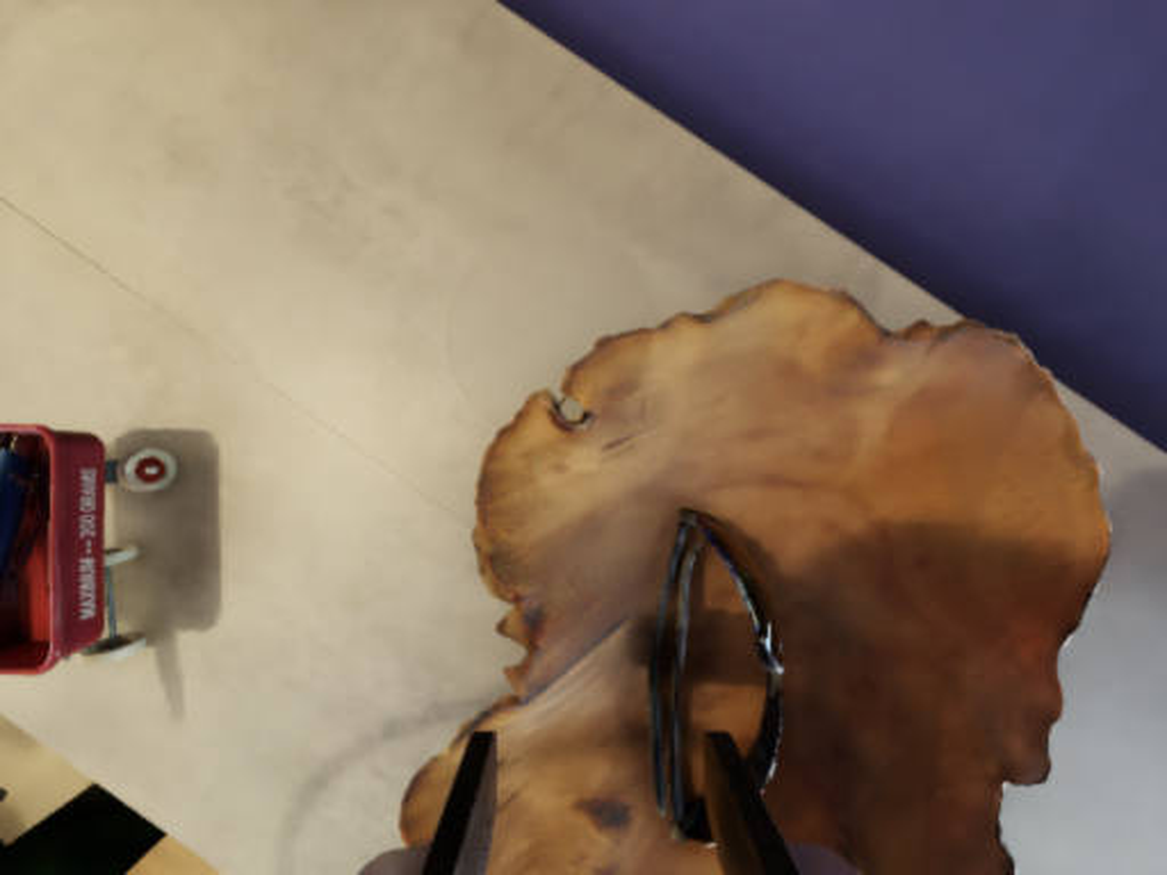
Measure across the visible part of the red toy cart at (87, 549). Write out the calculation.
Actual size: about 10.8 cm
Edges: (87, 433), (87, 665)
Apparent size = 665 - 433 = 232 px
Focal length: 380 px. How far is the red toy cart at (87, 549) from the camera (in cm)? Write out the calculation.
Distance = focal length * actual size / apparent size = 380 * 10.8 / 232 = 17.7 cm
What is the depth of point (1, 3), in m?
0.193
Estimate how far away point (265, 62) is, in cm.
19.0
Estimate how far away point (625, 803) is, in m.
0.166
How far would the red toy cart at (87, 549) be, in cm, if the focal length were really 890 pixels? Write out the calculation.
Distance = focal length * actual size / apparent size = 890 * 10.8 / 232 = 41.4 cm
